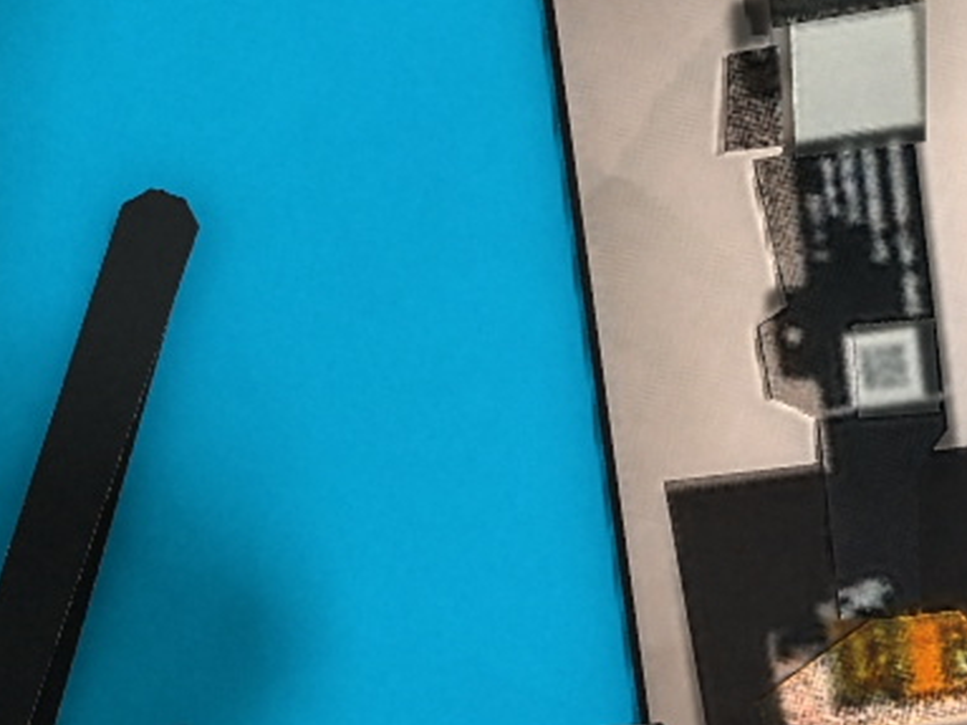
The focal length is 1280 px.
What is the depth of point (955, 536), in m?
0.147
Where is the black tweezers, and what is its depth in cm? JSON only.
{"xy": [74, 531], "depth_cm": 14.9}
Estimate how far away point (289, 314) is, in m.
0.150
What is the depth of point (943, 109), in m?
0.145
